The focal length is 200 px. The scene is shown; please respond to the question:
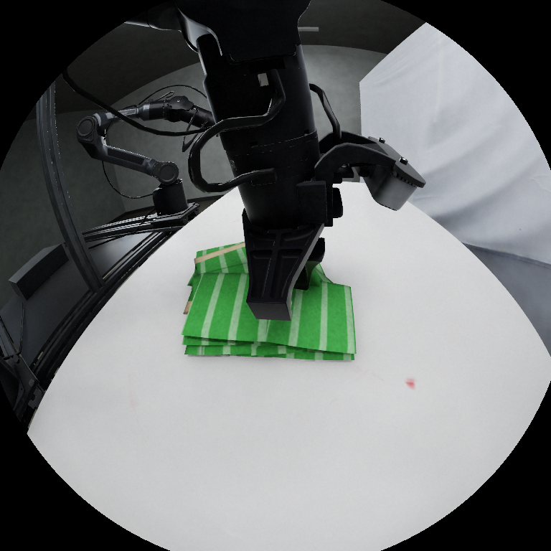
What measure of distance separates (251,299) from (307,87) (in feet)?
0.37

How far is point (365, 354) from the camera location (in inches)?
6.59

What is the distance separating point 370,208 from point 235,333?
0.52 m

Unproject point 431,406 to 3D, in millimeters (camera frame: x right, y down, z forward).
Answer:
(133, 111, 111)

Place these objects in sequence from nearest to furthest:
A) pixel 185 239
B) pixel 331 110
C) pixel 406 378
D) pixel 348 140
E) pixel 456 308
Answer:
pixel 331 110 → pixel 348 140 → pixel 406 378 → pixel 456 308 → pixel 185 239

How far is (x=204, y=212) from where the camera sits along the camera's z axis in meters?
0.57

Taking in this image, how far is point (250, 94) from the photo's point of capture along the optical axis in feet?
0.21

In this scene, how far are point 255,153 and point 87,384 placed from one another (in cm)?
27.5

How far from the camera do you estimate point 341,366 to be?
0.530ft

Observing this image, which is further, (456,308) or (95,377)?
(456,308)

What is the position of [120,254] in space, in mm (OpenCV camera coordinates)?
(-405, -55, 420)

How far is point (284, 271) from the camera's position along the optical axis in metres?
0.11

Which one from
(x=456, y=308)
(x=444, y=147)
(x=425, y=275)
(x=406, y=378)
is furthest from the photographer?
(x=444, y=147)

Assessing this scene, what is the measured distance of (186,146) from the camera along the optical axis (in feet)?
1.30

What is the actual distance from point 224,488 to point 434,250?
18.28 inches

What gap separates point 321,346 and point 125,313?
0.856 feet

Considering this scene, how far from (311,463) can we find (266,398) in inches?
2.54

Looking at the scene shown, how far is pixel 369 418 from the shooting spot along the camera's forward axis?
11.8 cm

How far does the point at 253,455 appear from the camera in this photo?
0.340ft

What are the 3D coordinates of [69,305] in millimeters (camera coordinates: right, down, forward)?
(-425, 61, 261)

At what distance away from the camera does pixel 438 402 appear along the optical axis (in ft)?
0.37

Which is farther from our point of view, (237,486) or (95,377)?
(95,377)

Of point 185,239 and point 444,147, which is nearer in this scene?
point 185,239
